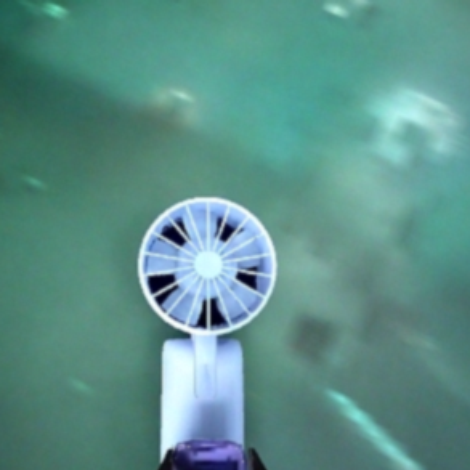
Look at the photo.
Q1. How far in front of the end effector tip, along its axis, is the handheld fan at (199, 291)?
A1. Approximately 3.8 centimeters

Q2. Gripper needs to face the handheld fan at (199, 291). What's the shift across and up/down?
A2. Left by 0.3 centimeters, up by 4.0 centimeters

